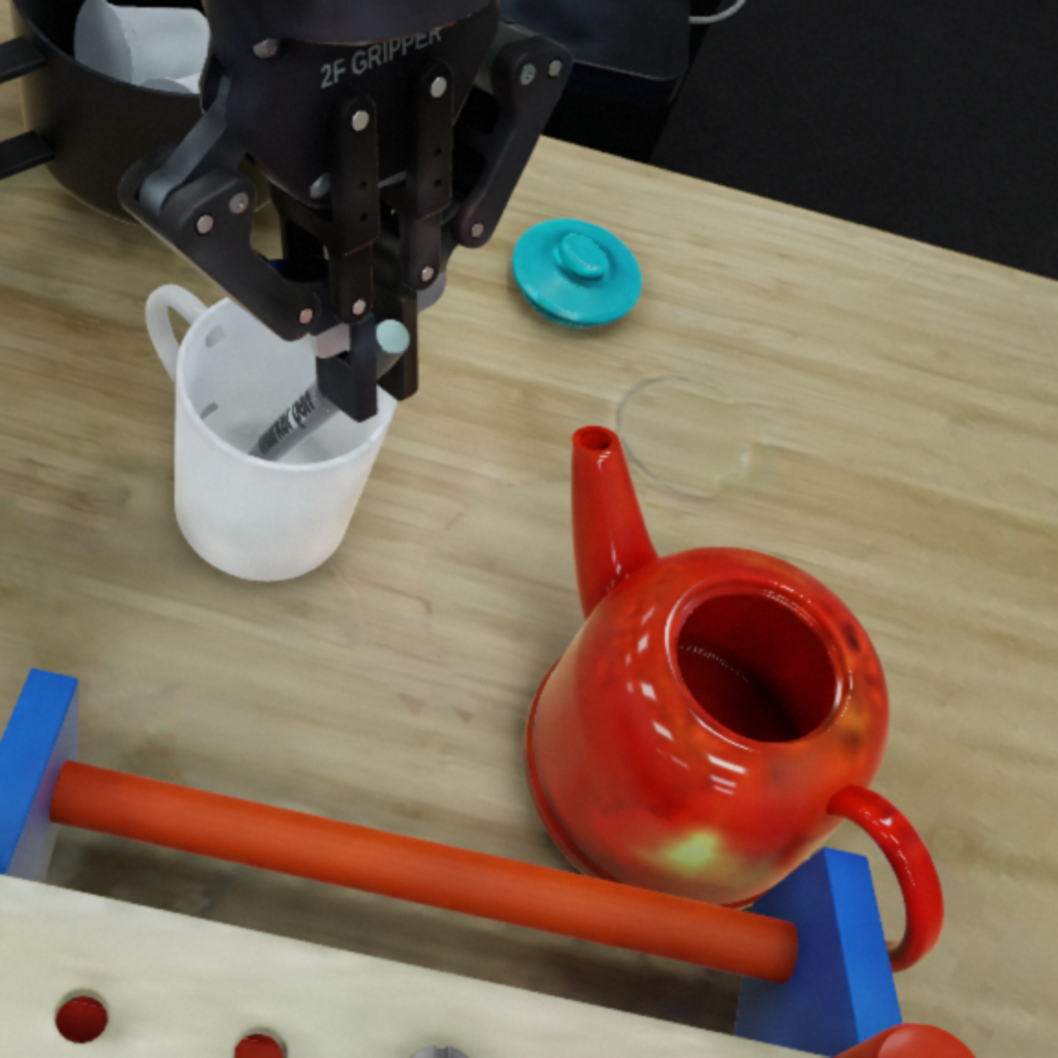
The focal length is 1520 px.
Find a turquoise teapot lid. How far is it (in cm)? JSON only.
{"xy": [586, 263], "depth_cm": 62.4}
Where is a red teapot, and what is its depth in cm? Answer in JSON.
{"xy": [632, 730], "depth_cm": 45.4}
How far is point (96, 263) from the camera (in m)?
0.605
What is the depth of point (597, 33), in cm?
85.7
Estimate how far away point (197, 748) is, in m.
0.507
